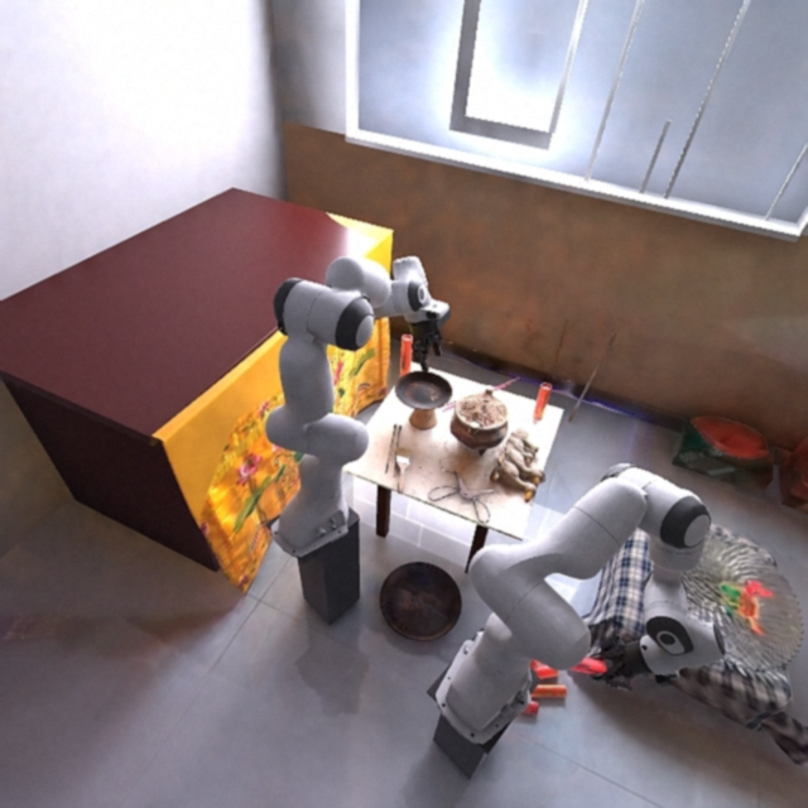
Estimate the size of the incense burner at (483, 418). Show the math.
True span ≈ 19.4 cm
Opposite edges: (454, 438), (505, 405)
Apparent span = √((505 − 454)² + (438 − 405)²) = 61 px
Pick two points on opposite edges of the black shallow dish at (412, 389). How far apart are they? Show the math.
True span ≈ 19.1 cm
Opposite edges: (395, 390), (453, 390)
Apparent span = 453 − 395 = 58 px
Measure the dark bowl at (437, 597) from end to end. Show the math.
True span ≈ 28.2 cm
Opposite edges: (380, 601), (461, 601)
Apparent span = 461 − 380 = 81 px
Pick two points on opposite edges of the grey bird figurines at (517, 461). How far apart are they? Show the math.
True span ≈ 14.2 cm
Opposite edges: (500, 454), (542, 471)
Apparent span = √((542 − 500)² + (471 − 454)²) = 45 px
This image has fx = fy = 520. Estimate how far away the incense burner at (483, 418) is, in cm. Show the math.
Depth = focal length × true span ÷ apparent span = 520 × 19.4 ÷ 61 = 165.4 cm
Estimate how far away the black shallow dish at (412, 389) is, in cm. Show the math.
Depth = focal length × true span ÷ apparent span = 520 × 19.1 ÷ 58 = 171.2 cm
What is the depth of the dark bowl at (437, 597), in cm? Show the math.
Depth = focal length × true span ÷ apparent span = 520 × 28.2 ÷ 81 = 181.0 cm
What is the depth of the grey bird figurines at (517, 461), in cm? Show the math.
Depth = focal length × true span ÷ apparent span = 520 × 14.2 ÷ 45 = 164.1 cm
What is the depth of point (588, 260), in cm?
224.4
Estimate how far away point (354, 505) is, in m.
2.12
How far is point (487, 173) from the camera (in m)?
2.19
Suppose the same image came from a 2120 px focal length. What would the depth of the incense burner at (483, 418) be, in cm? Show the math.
Depth = focal length × true span ÷ apparent span = 2120 × 19.4 ÷ 61 = 674.2 cm
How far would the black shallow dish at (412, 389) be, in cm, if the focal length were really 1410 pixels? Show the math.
Depth = focal length × true span ÷ apparent span = 1410 × 19.1 ÷ 58 = 464.3 cm
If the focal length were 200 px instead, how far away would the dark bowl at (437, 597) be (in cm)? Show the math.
Depth = focal length × true span ÷ apparent span = 200 × 28.2 ÷ 81 = 69.6 cm
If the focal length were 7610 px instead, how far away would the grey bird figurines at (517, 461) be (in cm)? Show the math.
Depth = focal length × true span ÷ apparent span = 7610 × 14.2 ÷ 45 = 2401.4 cm
